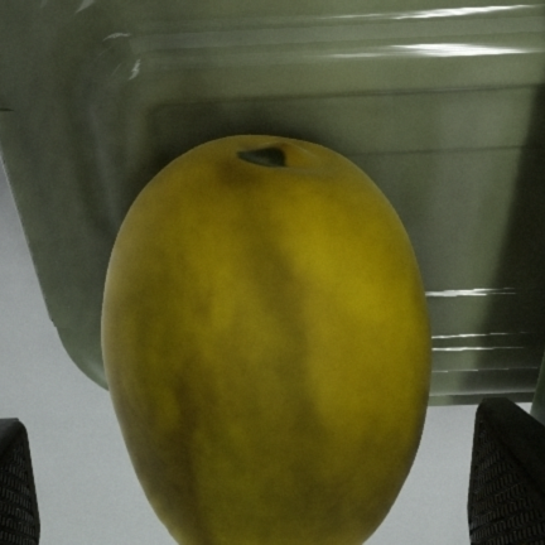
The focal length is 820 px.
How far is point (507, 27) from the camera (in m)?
0.112
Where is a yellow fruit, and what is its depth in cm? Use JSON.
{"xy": [281, 237], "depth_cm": 9.4}
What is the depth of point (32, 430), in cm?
26.2
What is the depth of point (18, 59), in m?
0.118
